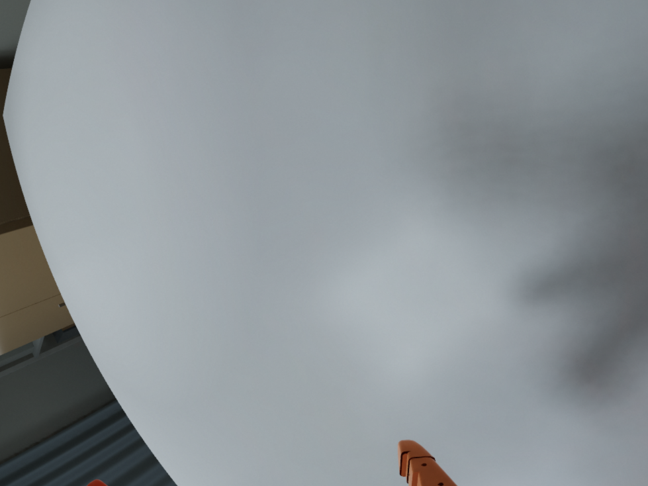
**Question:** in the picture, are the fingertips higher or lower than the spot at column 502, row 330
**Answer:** The fingertips are lower in the picture.

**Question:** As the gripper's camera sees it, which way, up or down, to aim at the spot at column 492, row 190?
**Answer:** Camera frame says up.

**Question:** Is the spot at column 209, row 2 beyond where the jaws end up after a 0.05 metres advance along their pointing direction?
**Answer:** Yes

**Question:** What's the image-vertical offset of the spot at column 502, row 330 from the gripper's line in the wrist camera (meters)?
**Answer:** Should be 0.019 metres up.

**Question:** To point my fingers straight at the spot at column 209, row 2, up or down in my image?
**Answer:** Go up.

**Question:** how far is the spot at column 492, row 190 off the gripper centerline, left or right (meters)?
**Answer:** 0.053 metres right or so.

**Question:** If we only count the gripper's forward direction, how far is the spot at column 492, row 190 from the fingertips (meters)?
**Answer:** 0.046 metres.

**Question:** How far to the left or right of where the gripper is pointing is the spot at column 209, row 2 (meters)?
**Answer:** Looks like 0.083 metres left.

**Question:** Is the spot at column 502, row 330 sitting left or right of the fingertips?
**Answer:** Right, I think.

